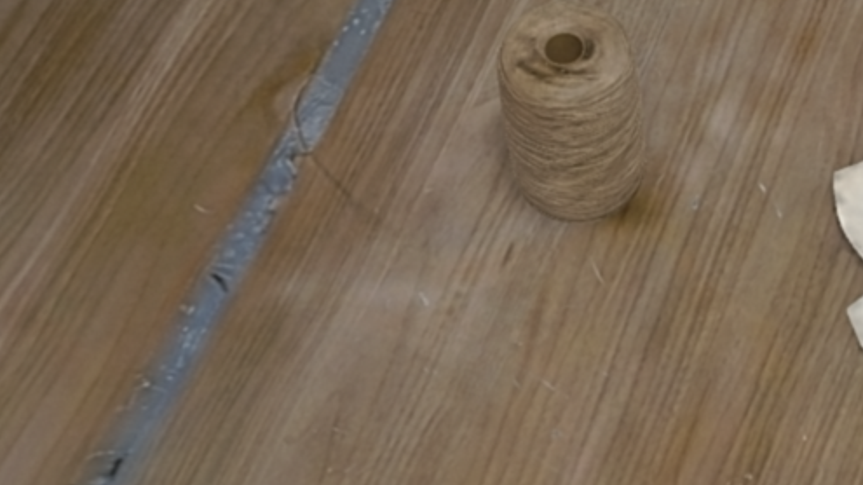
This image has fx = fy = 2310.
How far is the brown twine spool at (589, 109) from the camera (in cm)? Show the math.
Real span ≈ 6.8 cm
Opposite edges: (503, 118), (641, 105)
Span in the image = sqrt((641 - 503)^2 + (118 - 105)^2) = 139 px
Depth = focal length * real span / span in the image = 2310 * 6.8 / 139 = 113.0 cm
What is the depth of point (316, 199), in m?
1.203
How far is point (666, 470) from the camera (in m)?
1.105
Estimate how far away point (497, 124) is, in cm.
122.6
